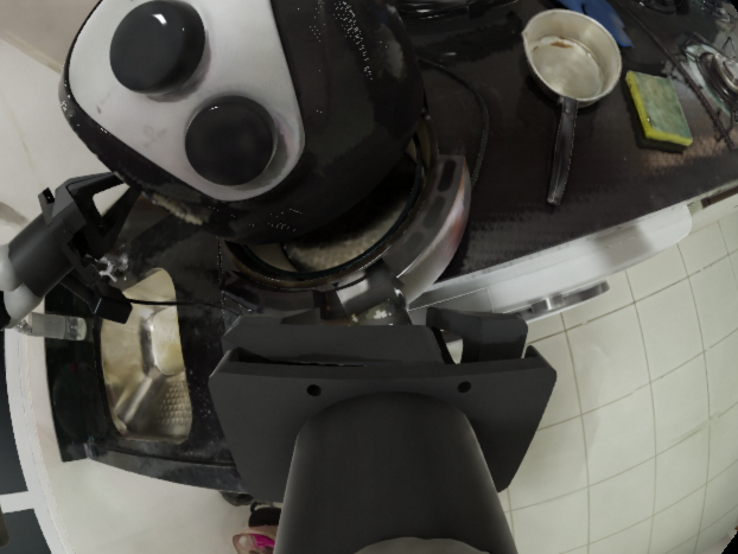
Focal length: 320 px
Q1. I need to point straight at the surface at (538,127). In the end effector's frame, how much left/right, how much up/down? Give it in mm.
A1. right 206mm, then up 152mm

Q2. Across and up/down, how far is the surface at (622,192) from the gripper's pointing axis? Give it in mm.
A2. right 292mm, then up 86mm

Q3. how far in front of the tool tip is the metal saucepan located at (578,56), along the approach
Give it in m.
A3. 0.182m

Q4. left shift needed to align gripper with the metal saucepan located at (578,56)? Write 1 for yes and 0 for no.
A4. 0

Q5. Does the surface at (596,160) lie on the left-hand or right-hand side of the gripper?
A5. right

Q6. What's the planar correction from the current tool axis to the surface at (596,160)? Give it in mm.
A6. right 268mm, then up 119mm

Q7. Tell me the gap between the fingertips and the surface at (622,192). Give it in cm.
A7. 32.5cm

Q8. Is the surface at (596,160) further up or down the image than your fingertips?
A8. up

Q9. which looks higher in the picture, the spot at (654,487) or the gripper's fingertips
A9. the gripper's fingertips

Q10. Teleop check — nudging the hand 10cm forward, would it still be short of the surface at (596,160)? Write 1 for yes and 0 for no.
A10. 1

